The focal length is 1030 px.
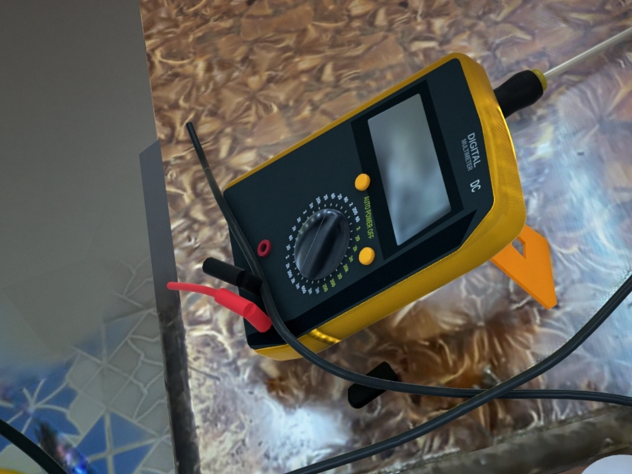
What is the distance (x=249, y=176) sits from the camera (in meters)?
0.69

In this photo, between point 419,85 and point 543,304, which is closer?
point 419,85

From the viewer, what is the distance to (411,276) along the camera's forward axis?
0.56 metres

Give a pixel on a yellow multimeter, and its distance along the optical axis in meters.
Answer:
(404, 150), 0.589 meters

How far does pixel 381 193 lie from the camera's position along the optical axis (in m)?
0.59

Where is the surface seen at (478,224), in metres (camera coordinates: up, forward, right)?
(0.006, 0.533, 0.084)

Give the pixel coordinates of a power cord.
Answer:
(603,314)

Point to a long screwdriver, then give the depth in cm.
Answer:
(518, 87), 73.3 cm

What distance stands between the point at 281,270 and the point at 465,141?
14.7 cm

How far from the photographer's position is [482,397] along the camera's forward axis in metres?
0.59

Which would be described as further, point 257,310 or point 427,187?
point 257,310

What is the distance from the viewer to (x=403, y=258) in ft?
1.85

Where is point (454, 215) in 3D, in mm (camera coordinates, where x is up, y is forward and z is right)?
(12, 546, 73)

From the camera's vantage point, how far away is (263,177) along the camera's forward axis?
2.225 ft

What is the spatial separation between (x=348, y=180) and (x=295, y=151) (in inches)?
2.35

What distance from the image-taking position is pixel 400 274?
0.56m

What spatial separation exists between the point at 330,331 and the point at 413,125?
0.416 feet

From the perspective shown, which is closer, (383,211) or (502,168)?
(502,168)

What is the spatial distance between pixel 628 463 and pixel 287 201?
0.26 meters

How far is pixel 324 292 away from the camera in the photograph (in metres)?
0.60
